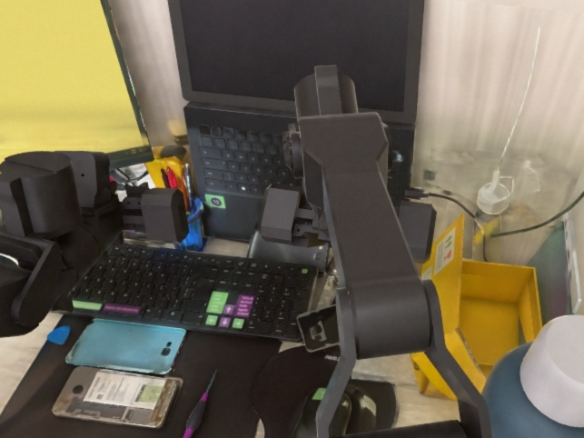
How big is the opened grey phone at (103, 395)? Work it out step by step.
Physical span ≈ 14.5 cm
Edge pixels: (62, 389), (170, 405)
Span in the image = √((170 - 62)² + (405 - 389)²) = 109 px
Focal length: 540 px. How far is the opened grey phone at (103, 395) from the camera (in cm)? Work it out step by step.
Depth = focal length · physical span / span in the image = 540 · 14.5 / 109 = 71.8 cm
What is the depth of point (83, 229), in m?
0.54
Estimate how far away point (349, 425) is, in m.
0.68
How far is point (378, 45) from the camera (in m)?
0.63
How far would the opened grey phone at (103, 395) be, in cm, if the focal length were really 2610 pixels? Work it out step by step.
Depth = focal length · physical span / span in the image = 2610 · 14.5 / 109 = 347.2 cm
